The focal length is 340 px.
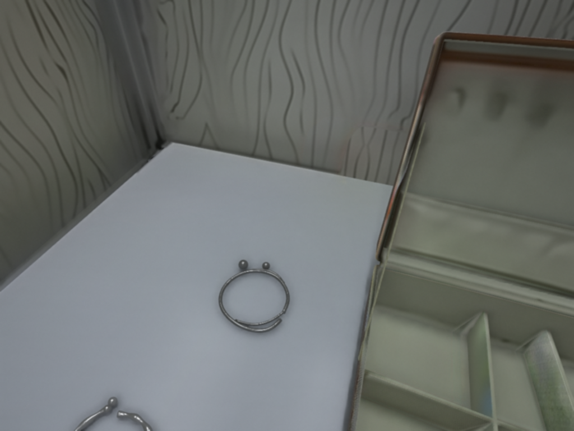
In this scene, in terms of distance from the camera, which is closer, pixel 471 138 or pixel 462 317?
pixel 471 138

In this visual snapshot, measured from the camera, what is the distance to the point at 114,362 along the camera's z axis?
0.280m

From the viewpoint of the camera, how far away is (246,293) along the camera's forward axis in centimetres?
33.3

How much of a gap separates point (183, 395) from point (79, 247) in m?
0.218

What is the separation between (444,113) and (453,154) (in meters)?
0.032

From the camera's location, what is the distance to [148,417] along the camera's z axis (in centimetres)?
24.9

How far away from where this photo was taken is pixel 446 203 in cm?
26.9

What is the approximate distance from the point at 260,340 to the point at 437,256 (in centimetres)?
16.8

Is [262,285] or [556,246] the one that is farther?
[262,285]

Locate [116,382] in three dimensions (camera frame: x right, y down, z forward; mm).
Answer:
(-135, 133, 267)

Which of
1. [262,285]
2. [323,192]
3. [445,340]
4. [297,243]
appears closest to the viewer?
[445,340]

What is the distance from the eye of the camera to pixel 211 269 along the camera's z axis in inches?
14.01

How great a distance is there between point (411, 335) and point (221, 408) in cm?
16.9

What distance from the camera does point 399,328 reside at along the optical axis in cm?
30.2

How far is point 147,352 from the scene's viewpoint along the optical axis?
0.286 metres

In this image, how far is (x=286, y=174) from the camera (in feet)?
1.609

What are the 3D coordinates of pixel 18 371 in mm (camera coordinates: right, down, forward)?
(-218, 126, 273)
